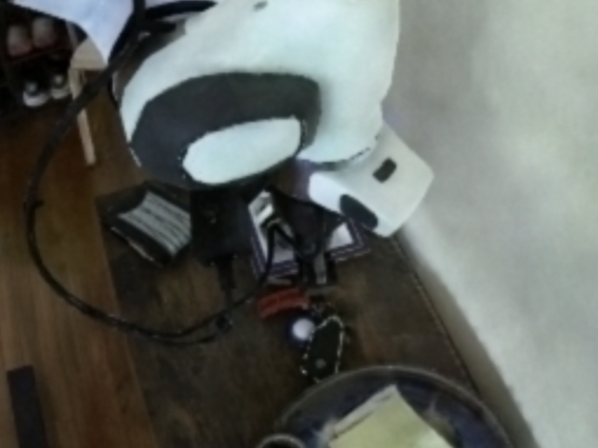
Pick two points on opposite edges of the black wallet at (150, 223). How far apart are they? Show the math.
Real size ≈ 8.8 cm
Endpoints: (132, 248), (172, 195)
Apparent size = sqrt((172 - 132)^2 + (248 - 195)^2) = 66 px
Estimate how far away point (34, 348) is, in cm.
139.0
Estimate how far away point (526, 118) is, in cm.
41.7
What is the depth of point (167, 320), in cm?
64.6
